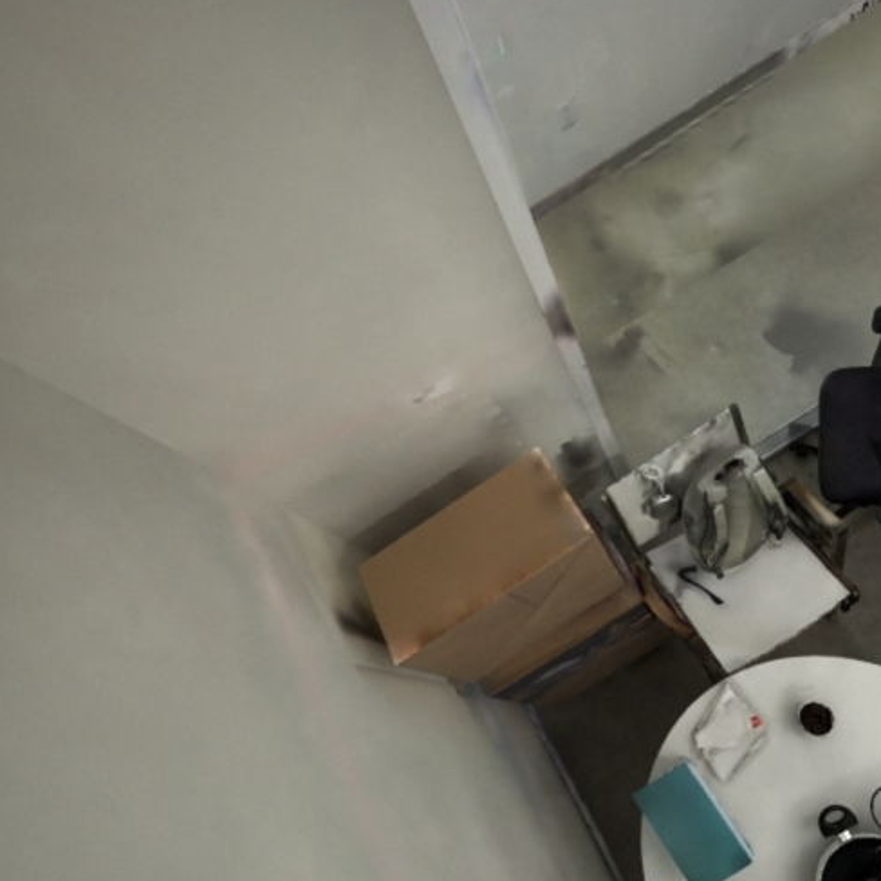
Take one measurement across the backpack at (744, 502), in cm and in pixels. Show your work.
Real size ≈ 33.0 cm
Opposite edges: (692, 553), (776, 473)
Size in the image = √((776 - 692)² + (553 - 473)²) = 116 px
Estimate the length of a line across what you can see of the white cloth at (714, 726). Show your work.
Real size ≈ 15.1 cm
Opposite edges: (695, 740), (745, 706)
Size in the image = √((745 - 695)² + (740 - 706)²) = 60 px
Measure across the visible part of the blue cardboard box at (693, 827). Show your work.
Real size ≈ 16.0 cm
Opposite edges: (664, 846), (723, 808)
Size in the image = √((723 - 664)² + (846 - 808)²) = 70 px
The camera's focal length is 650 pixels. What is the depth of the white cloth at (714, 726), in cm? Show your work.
Distance from the camera = focal length · real size / size in the image = 650 · 15.1 / 60 = 163.6 cm
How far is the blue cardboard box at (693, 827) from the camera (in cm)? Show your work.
Distance from the camera = focal length · real size / size in the image = 650 · 16.0 / 70 = 148.6 cm
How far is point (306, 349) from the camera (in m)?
1.19
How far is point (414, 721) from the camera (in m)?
1.50
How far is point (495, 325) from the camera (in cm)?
135.7
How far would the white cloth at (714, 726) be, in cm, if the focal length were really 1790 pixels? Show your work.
Distance from the camera = focal length · real size / size in the image = 1790 · 15.1 / 60 = 450.5 cm
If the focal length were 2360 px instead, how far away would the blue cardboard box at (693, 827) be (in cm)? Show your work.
Distance from the camera = focal length · real size / size in the image = 2360 · 16.0 / 70 = 539.4 cm
